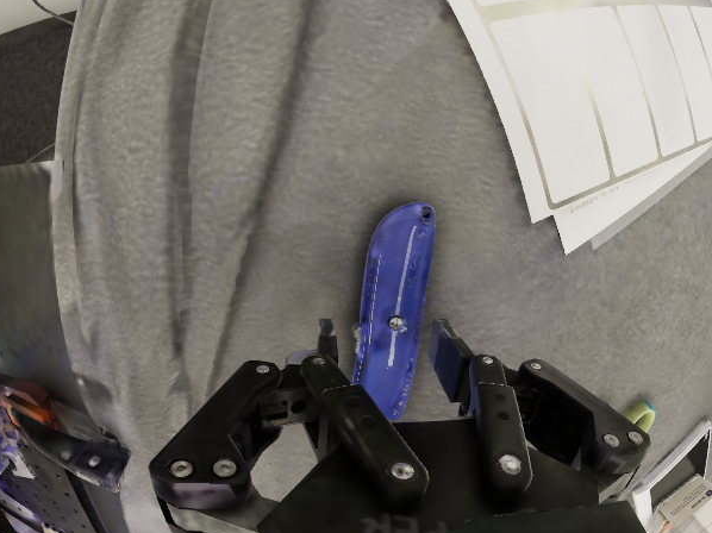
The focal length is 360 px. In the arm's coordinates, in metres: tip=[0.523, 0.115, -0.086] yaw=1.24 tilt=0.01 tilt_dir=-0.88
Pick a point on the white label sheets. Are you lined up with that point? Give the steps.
White label sheets: at (566, 5)
Going straight down, the gripper lands at: (381, 332)
Gap right in the picture ≈ 0.099 m
Gap up in the picture ≈ 0.183 m
Picture right, in the arm's axes = (cos(yaw), sin(yaw)) = (cos(1.24), sin(1.24)) = (0.325, 0.946)
Picture up, in the arm's axes = (-sin(yaw), cos(yaw)) = (-0.946, 0.325)
Move = gap right · picture right + gap up · picture up = 0.099 · (0.325, 0.946) + 0.183 · (-0.946, 0.325) = (-0.141, 0.153) m
Goal = tip + move = (0.523, 0.115) + (-0.141, 0.153) = (0.382, 0.268) m
Distance to move = √((-0.141)² + 0.153²) = 0.208 m
Lined up (within 0.02 m)? 0.208 ≥ 0.02, so no
